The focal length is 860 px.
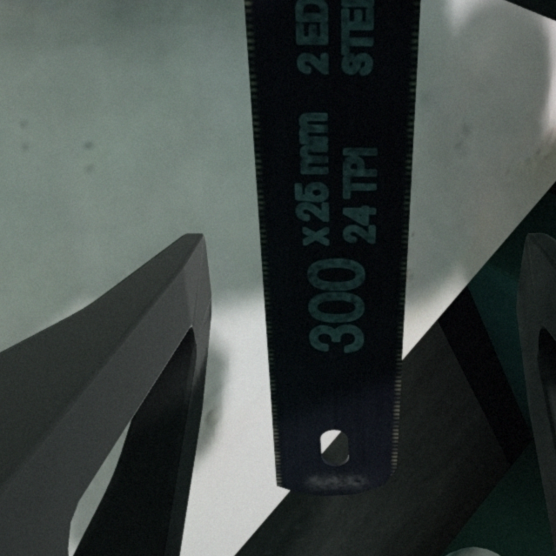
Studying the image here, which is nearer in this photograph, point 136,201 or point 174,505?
point 174,505

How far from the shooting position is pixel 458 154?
1.071 ft

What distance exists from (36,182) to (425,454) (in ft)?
6.088

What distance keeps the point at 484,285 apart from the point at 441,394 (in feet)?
1.063

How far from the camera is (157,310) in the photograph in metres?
0.099

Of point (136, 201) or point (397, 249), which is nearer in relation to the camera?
point (397, 249)

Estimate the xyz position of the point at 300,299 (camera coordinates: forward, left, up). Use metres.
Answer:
(0.141, -0.004, -0.003)

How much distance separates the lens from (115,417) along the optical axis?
8.6 cm

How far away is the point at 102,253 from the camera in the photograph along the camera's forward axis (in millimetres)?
241

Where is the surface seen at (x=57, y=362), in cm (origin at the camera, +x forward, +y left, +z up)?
(8.2, 2.0, -0.8)

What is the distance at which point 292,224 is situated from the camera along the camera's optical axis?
0.434 ft

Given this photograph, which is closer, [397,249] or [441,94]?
[397,249]

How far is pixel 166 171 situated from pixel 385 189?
0.410 feet

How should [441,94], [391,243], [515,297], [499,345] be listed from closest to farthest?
[391,243]
[441,94]
[515,297]
[499,345]

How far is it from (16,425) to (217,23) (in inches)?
6.99

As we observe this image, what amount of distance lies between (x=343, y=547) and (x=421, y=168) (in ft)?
5.669

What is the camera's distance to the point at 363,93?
11.8 cm

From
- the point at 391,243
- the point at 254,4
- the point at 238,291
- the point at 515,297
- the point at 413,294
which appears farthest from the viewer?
the point at 515,297

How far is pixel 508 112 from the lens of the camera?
0.335m

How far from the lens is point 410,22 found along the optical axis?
0.111 metres

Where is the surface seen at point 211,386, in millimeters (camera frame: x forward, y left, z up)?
(296, 22, -36)

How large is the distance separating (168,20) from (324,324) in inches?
4.37

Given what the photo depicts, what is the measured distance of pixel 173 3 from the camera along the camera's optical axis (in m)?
0.218
